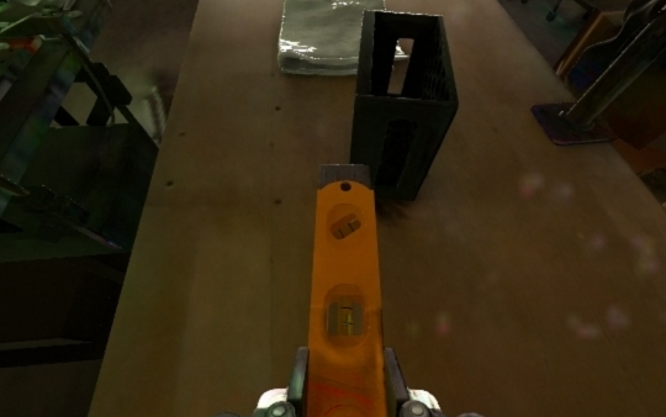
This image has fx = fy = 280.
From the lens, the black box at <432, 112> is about 0.212 meters away.
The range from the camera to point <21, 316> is 0.824 meters.
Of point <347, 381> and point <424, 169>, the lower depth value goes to point <347, 381>.
